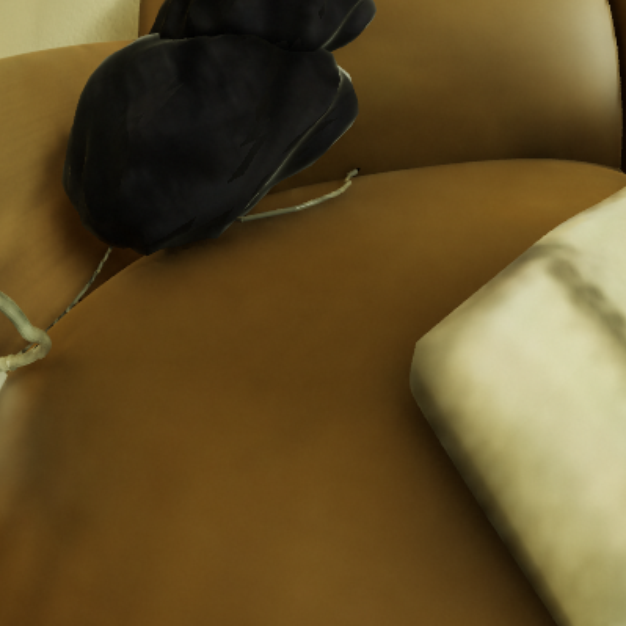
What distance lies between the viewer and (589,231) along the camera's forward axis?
83 mm

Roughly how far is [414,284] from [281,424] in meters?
0.071

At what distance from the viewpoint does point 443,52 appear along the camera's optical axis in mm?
290

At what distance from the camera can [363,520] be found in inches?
2.87

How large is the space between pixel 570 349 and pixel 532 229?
0.111 m

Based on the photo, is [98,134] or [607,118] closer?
[98,134]

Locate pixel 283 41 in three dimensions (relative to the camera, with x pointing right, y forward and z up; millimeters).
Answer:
(-19, 165, 143)

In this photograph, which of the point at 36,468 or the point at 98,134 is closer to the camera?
the point at 36,468

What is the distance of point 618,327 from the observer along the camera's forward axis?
0.061m

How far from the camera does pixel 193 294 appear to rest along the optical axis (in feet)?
0.580

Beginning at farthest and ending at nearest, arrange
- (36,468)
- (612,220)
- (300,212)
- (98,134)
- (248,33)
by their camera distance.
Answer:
(300,212) > (98,134) > (248,33) > (36,468) > (612,220)

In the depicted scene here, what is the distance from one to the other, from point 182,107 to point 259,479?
0.560 ft

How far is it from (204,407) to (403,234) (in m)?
0.118

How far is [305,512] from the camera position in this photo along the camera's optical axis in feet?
0.255

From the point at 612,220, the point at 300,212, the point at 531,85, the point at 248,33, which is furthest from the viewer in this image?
the point at 531,85

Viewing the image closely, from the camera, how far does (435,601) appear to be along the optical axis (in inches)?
2.15

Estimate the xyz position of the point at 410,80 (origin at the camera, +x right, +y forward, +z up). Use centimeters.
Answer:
(9.3, 31.5, 22.8)

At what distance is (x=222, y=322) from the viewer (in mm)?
148

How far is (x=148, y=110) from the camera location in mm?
165

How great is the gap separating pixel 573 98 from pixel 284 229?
0.339 metres

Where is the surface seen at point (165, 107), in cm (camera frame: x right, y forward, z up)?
(-7.7, 16.4, 10.3)

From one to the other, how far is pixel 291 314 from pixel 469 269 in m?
0.070

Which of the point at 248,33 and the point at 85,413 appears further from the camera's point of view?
the point at 248,33
